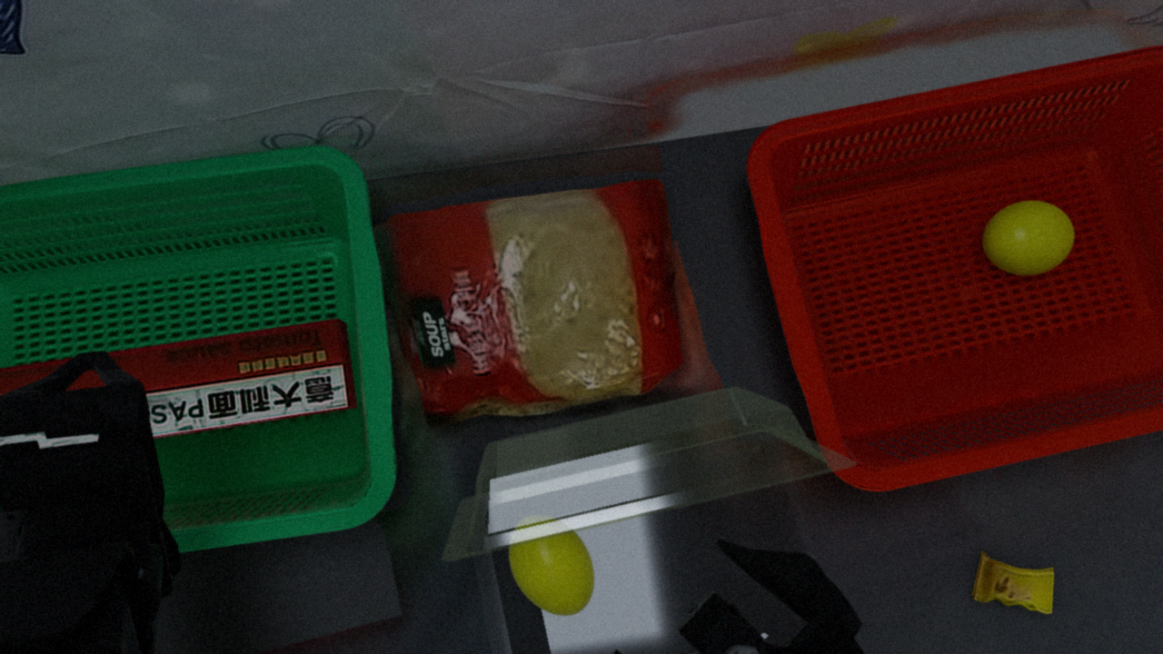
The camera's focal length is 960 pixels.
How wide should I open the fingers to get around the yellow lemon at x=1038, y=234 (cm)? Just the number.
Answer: 6.3
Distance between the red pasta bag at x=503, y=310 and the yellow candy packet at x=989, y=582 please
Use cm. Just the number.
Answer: 40.2
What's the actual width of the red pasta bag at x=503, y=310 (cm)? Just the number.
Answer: 21.1
